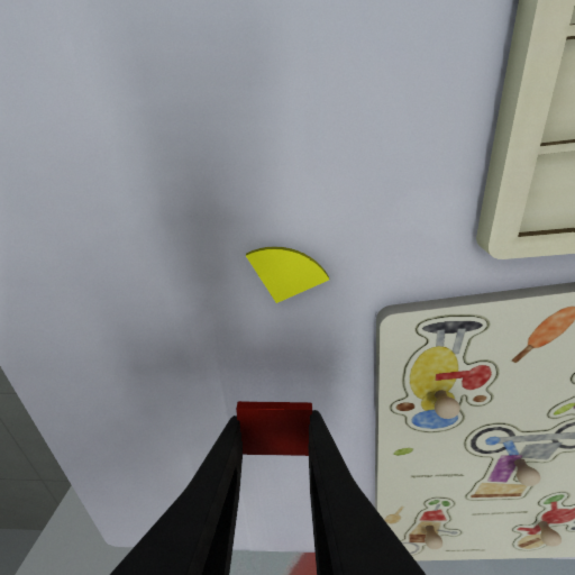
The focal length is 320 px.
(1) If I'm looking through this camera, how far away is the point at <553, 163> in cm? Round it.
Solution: ~10 cm
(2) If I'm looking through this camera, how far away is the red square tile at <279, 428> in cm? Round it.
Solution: ~11 cm
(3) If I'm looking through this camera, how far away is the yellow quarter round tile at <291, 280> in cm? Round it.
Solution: ~13 cm
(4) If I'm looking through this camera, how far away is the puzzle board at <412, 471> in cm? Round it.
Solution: ~18 cm
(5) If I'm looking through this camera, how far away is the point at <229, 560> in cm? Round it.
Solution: ~9 cm
